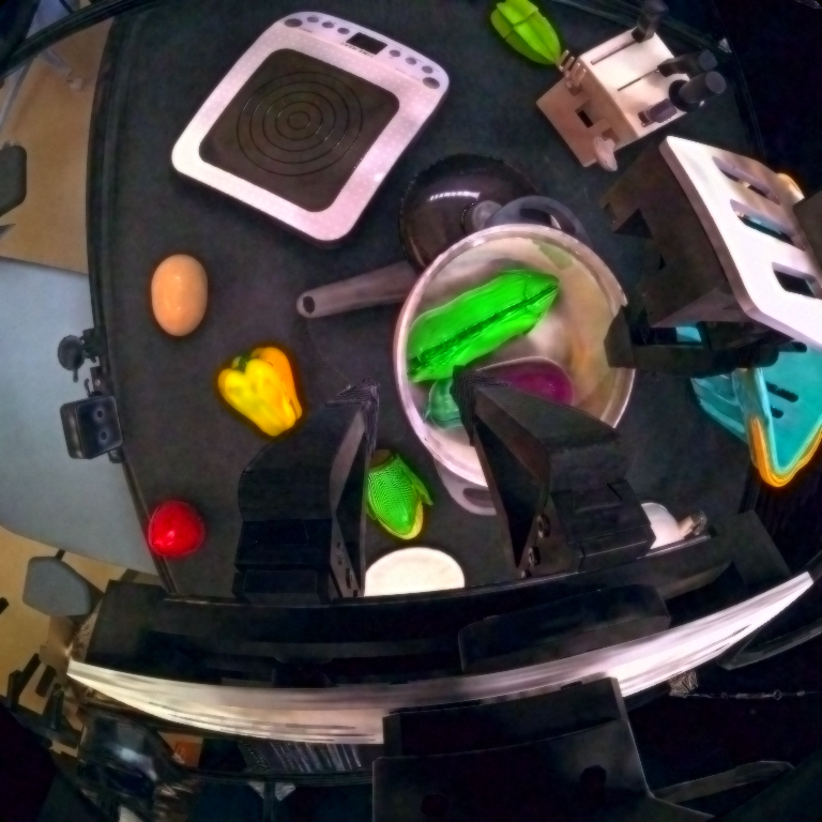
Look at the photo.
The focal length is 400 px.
how far is the spot at [125, 343] in front of gripper along the direction its pointing Answer: roughly 13.2 centimetres
Which is more near to the fingers, the green toy vegetable at pixel [537, 40] or the toy pea pod at pixel [517, 289]? Answer: the toy pea pod
Robot, how far are your fingertips from the frying pan at pixel [356, 295]? Answer: roughly 12.5 centimetres
